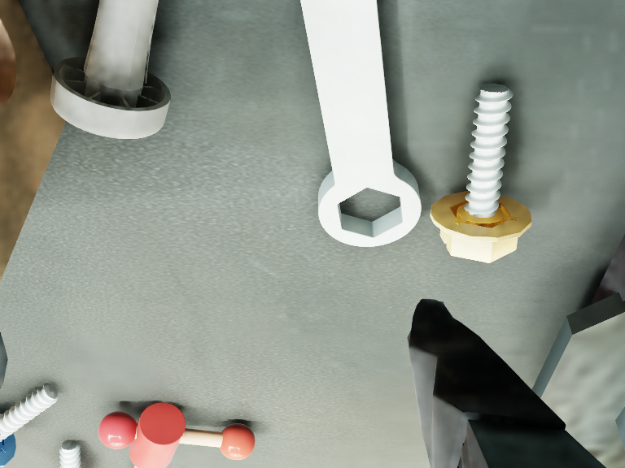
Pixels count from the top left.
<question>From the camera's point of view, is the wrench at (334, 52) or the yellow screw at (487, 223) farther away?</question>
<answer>The yellow screw lies farther out.</answer>
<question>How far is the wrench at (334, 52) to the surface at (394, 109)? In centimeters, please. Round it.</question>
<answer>It's about 4 centimeters.</answer>
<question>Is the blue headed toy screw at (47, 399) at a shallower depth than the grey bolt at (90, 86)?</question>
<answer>No.</answer>
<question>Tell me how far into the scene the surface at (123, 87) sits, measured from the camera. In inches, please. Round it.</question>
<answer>I'd say 8 inches.</answer>
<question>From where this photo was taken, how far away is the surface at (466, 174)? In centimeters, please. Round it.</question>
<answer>It's about 25 centimeters away.</answer>
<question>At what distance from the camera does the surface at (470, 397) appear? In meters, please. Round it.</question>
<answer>0.08 meters, roughly.</answer>
